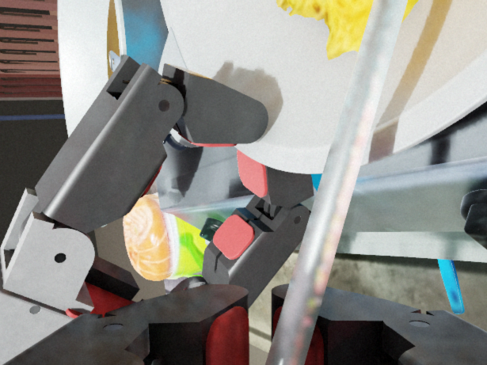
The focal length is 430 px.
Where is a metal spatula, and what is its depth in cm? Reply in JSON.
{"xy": [292, 316], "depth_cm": 13.6}
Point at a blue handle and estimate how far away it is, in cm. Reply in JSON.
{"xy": [451, 283], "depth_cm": 59.5}
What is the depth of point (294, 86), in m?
0.262
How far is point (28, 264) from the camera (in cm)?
21.5
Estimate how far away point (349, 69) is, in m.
0.230
